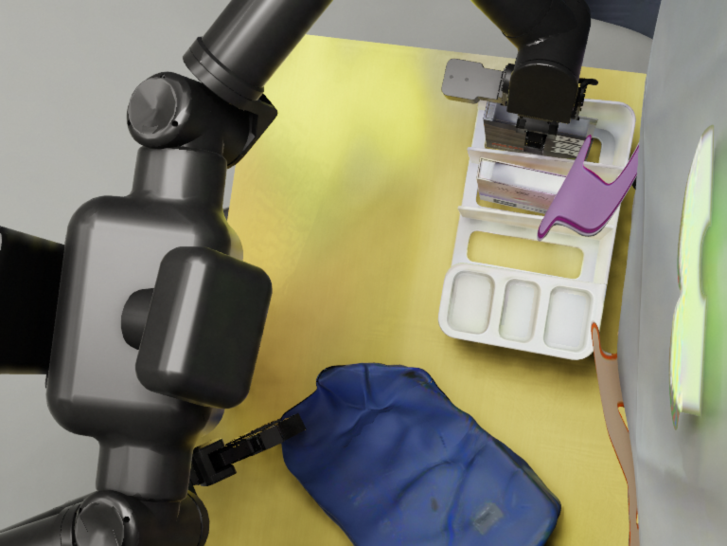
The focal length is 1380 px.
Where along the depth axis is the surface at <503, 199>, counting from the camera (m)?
approximately 2.07m
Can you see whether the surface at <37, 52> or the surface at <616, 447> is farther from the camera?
the surface at <37, 52>
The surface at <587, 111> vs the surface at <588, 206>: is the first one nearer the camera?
no
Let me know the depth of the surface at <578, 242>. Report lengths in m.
approximately 2.11m
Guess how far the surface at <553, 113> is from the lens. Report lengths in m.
approximately 1.61m
